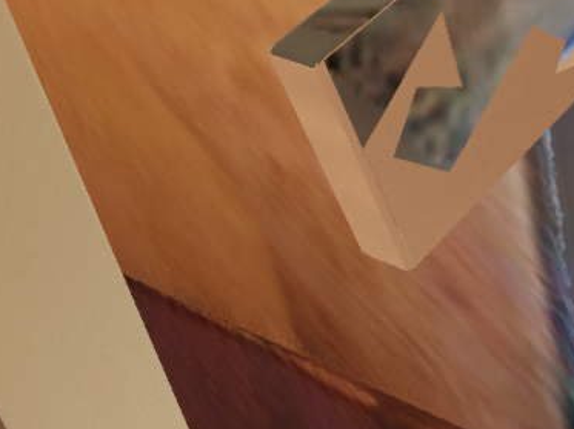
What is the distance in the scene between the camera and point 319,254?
66.1 centimetres

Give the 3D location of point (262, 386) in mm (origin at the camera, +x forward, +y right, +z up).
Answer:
(835, -13, -93)

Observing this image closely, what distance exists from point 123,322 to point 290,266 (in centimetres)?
41.6

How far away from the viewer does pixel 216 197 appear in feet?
2.261

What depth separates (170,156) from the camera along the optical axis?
2.272ft

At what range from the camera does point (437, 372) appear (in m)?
0.660

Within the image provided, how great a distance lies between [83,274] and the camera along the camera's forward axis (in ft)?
0.853

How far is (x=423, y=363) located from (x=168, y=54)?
0.563 feet

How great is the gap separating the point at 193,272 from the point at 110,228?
0.187 feet

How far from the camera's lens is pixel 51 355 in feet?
0.853

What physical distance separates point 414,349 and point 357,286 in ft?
0.121

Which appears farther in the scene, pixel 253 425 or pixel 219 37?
pixel 253 425

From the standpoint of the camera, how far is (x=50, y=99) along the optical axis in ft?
2.409

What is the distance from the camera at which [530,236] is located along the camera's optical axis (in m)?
0.552

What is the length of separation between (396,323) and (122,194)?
167 millimetres

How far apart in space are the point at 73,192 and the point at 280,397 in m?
0.586

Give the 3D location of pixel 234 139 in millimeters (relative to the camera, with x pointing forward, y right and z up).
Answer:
(645, -22, 32)

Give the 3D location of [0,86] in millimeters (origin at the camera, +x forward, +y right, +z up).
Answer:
(235, -43, 19)

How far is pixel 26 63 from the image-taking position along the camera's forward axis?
237 mm
